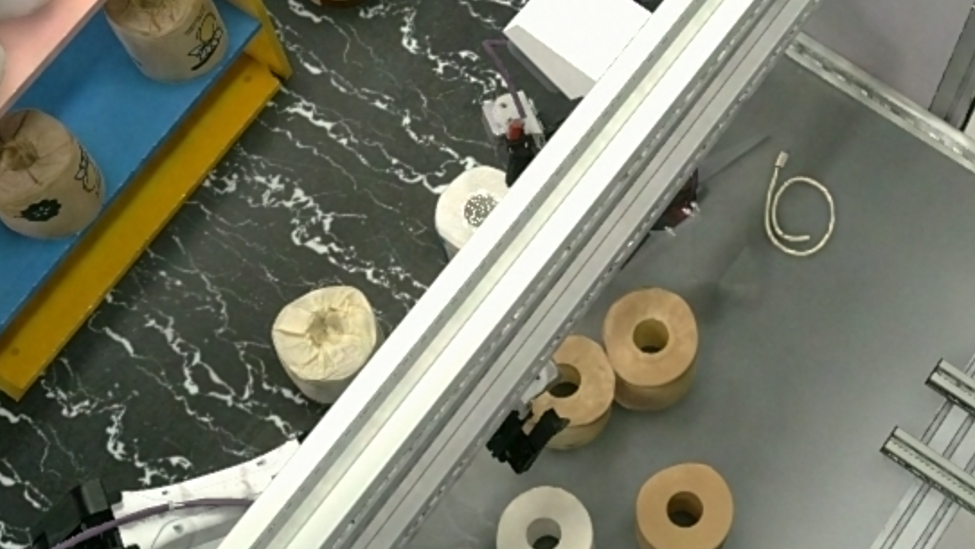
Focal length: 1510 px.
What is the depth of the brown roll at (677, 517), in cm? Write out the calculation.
Actual span ≈ 10.4 cm
Edges: (637, 517), (733, 517)
Span in pixels = 733 − 637 = 96 px
Distance = focal length × actual span ÷ span in pixels = 1510 × 10.4 ÷ 96 = 163.6 cm
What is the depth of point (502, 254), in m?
0.77
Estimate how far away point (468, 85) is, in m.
1.89
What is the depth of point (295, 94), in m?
1.88
